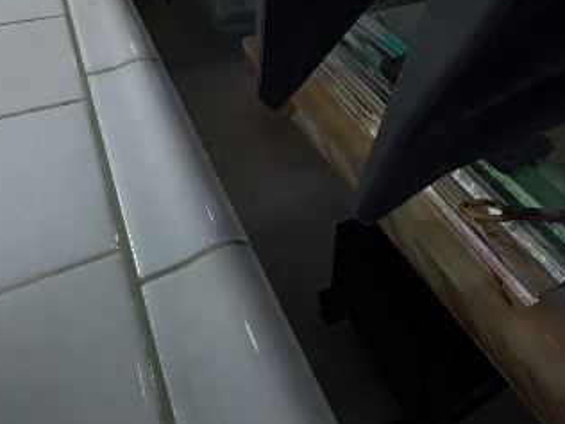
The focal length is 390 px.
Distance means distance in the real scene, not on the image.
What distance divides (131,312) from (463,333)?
63.3 cm

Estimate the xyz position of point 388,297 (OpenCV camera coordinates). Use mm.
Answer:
(200, 152, 694)

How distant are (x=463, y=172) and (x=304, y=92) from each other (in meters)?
0.22

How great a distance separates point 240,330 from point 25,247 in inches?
3.76

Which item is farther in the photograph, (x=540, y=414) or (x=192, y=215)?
(x=540, y=414)

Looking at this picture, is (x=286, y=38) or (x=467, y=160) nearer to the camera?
(x=467, y=160)

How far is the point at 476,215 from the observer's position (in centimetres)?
27.9

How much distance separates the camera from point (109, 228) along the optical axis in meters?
0.18

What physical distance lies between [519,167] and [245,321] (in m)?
0.30

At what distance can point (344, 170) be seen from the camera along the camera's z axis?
407mm

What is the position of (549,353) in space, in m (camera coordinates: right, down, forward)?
(0.192, 0.100, 0.257)

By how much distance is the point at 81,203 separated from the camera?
189mm

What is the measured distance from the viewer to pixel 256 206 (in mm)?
1398

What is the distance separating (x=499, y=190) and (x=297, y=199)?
106.6 cm

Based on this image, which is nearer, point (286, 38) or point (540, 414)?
point (286, 38)

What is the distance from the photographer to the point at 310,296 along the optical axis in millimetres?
1171

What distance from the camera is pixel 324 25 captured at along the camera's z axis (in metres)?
0.14

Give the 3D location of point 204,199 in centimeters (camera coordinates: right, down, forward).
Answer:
(-3.1, -0.6, 18.1)

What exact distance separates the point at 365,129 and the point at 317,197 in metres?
1.00

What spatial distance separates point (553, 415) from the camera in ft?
0.81

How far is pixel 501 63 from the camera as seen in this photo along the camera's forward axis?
84 mm

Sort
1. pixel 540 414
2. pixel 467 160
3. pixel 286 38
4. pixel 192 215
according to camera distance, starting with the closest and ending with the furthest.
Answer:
1. pixel 467 160
2. pixel 286 38
3. pixel 192 215
4. pixel 540 414

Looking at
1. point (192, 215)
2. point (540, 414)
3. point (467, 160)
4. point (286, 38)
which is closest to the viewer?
point (467, 160)
